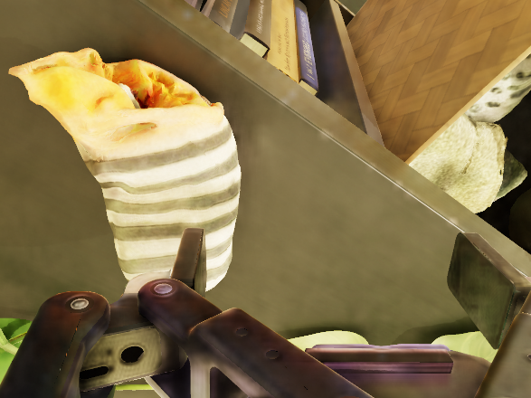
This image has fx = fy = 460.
(1) I want to touch point x=128, y=72. How should I move, in my own frame? (Unit: m) No need to be exact. Answer in JSON. Use signs: + is right and down and forward.
Solution: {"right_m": -0.08, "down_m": -0.06, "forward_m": 0.05}
(2) With 0.67 meters more along my pointing direction, would I still be short of the slim purple book @ x=304, y=37? Answer in JSON.
Solution: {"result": false}
(3) Would point x=283, y=266 remain out ahead of the end effector after it moves 0.2 meters forward? Answer in JSON.
Solution: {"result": false}
(4) how much further forward from the fingertips to point x=30, y=148
(Unit: m) No need to be exact. Answer in JSON.
Solution: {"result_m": 0.08}
(5) To get the tool pointing straight at point x=283, y=266, which way do I go and by how much? (Unit: m) No need to be exact. Answer in JSON. Positive means right and down.
Solution: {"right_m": -0.01, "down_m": 0.06}
(6) What left-right shift would put the TCP in line with point x=30, y=148? (Unit: m) No need to be exact. Answer in JSON. Count right as positive.
Solution: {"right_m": -0.14}
